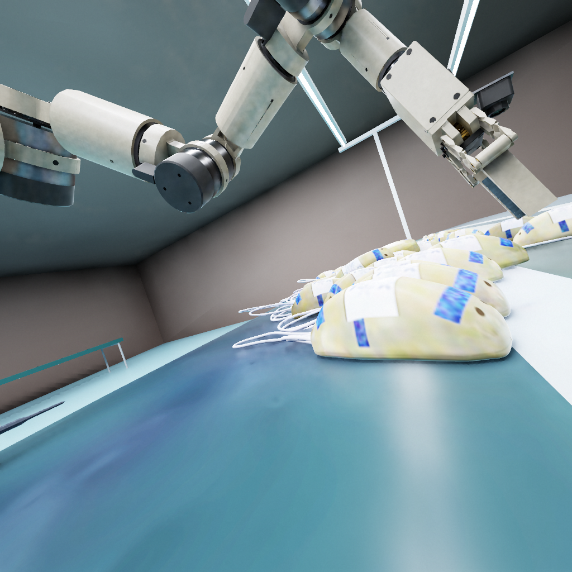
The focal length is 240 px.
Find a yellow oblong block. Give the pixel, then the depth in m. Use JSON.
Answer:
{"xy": [430, 317], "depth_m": 0.094}

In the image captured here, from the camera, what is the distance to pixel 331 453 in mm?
68

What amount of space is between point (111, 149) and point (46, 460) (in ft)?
1.323

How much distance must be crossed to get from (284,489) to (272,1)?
0.396 meters

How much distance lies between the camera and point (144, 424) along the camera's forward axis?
0.134m

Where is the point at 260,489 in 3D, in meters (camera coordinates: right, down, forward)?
(-0.007, 0.054, 0.064)

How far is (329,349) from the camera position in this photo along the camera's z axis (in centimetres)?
13.3

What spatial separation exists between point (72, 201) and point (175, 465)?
58.8cm

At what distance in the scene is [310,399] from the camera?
0.101 metres

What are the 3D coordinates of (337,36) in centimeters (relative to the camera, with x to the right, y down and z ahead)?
(6.3, -30.6, 29.9)

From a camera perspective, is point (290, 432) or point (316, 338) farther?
point (316, 338)

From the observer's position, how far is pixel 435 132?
234mm

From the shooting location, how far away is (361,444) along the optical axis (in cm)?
6.8

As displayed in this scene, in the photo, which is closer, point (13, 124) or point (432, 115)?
point (432, 115)

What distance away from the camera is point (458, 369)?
8.7 centimetres

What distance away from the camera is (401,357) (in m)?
0.104

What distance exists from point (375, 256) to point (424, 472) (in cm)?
26.4

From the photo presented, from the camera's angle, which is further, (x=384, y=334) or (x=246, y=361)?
(x=246, y=361)
